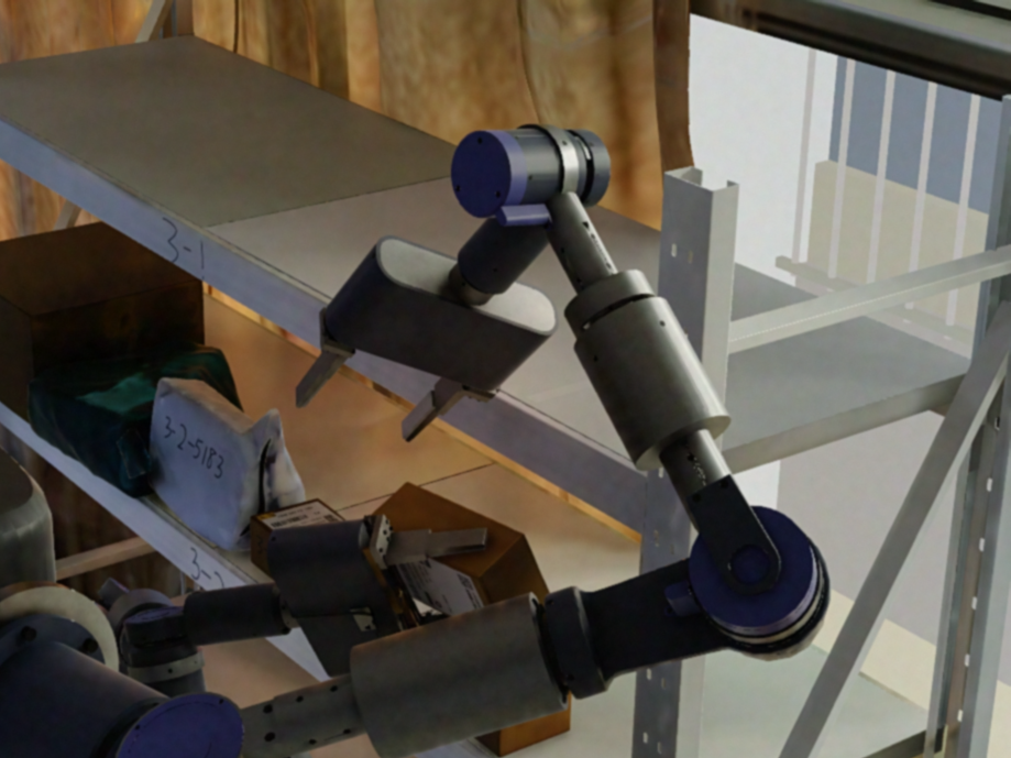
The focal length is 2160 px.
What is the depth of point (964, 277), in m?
1.771
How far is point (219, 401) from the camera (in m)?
2.382
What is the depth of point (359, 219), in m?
2.232
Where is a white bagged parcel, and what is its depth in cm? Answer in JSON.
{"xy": [209, 494], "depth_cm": 234.7}
